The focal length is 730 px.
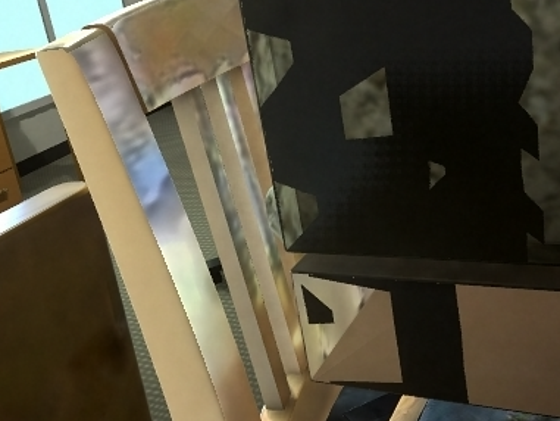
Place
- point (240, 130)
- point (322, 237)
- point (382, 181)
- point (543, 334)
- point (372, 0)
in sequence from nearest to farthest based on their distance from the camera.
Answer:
point (372, 0) → point (382, 181) → point (322, 237) → point (543, 334) → point (240, 130)

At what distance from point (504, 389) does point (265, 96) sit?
0.162m

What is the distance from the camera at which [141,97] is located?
408 millimetres

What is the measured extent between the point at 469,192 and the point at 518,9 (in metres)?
0.068

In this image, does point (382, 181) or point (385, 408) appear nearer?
point (382, 181)

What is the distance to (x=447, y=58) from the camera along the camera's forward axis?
0.259 meters

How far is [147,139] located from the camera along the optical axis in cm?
41.0

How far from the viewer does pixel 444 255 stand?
0.290 meters

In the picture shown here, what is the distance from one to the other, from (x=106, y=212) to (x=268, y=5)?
0.178m

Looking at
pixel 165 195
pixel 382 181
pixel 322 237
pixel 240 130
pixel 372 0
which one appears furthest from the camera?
pixel 240 130

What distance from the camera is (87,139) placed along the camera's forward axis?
15.52 inches

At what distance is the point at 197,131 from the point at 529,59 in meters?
0.287

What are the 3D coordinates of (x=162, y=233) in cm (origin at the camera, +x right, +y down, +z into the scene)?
(-6.6, 1.3, 40.7)

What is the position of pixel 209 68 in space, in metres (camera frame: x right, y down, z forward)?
(-0.050, -0.100, 0.512)

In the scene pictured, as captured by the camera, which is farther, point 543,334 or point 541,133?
point 543,334

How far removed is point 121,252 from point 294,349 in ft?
0.740

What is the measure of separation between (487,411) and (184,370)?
14.23 inches

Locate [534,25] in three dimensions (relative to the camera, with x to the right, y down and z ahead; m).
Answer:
(0.090, -0.066, 0.261)

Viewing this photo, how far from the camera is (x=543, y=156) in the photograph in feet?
0.911

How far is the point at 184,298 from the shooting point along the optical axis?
414 mm

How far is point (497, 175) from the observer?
26.8 cm

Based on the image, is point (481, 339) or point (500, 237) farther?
point (481, 339)

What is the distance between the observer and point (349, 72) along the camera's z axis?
277 mm
